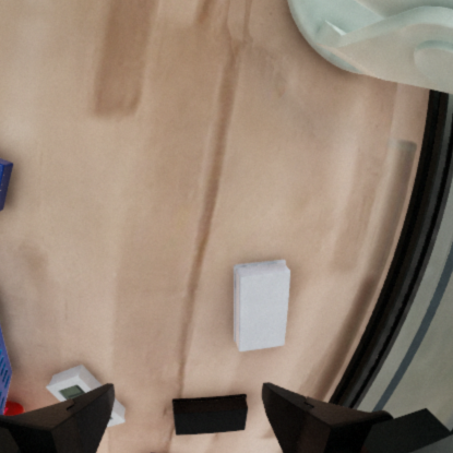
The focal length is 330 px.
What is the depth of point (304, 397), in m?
0.122
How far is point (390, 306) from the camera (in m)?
0.188
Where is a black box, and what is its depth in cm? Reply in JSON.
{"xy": [219, 414], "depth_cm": 20.8}
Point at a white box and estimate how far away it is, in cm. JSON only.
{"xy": [267, 285], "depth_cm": 17.9}
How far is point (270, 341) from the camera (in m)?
0.190
